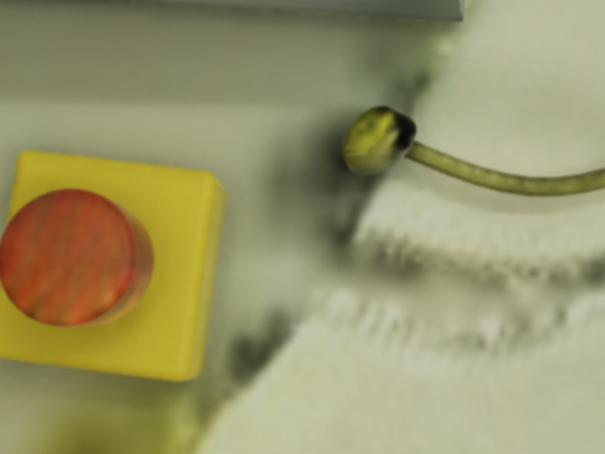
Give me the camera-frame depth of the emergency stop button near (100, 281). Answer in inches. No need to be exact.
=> 11 in
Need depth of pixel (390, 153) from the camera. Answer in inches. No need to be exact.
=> 13 in
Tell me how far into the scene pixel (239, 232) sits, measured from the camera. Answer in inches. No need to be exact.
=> 14 in
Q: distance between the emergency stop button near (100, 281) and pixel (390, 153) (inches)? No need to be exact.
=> 4 in
